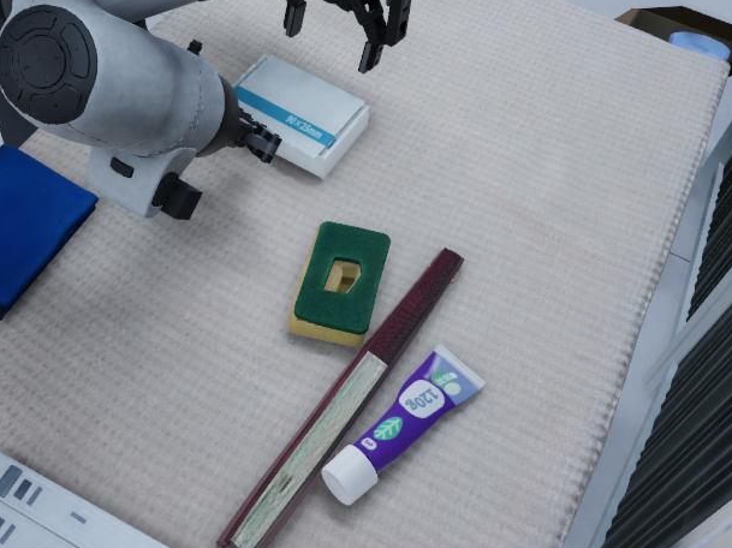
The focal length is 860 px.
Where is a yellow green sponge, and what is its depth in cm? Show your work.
Position in the image: (337, 252)
Edges: (323, 339), (352, 226)
Apparent span = sqrt((352 - 323)^2 + (339 - 226)^2) = 117 px
Actual span ≈ 11.0 cm
Distance from the camera = focal length * actual span / apparent span = 860 * 11.0 / 117 = 80.9 cm
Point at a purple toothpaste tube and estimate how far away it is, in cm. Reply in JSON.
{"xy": [418, 414], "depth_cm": 69.9}
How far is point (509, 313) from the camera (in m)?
0.792
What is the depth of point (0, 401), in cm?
70.8
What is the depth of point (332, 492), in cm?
67.1
